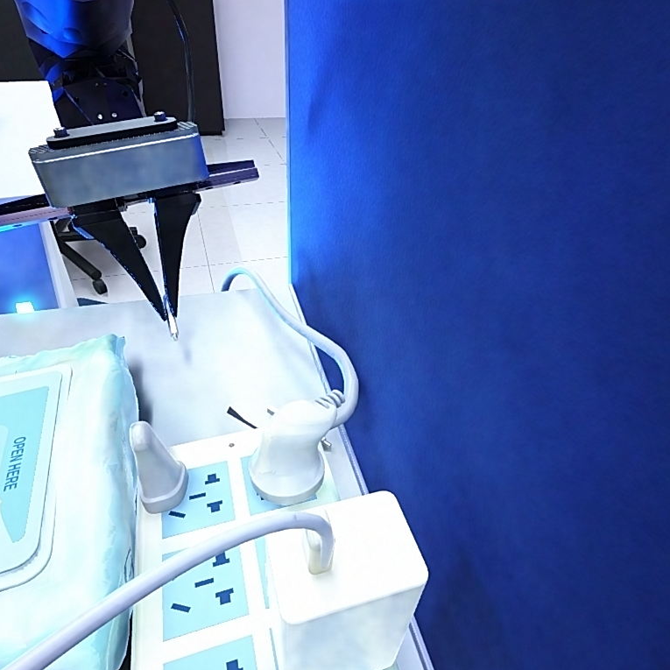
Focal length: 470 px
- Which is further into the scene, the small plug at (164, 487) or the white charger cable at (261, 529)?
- the small plug
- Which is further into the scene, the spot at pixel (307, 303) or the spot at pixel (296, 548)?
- the spot at pixel (307, 303)
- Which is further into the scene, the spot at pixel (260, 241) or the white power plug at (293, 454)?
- the spot at pixel (260, 241)
